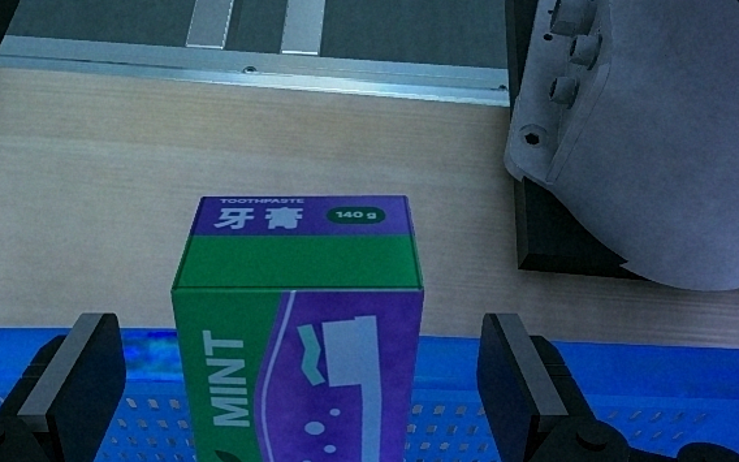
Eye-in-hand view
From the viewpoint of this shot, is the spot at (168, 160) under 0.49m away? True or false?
True
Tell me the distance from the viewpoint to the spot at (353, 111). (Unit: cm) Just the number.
40.1
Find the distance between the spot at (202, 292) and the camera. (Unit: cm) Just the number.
13.7
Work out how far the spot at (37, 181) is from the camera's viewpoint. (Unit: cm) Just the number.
36.2
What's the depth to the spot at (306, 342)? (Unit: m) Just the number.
0.145
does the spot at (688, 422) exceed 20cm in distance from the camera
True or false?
True
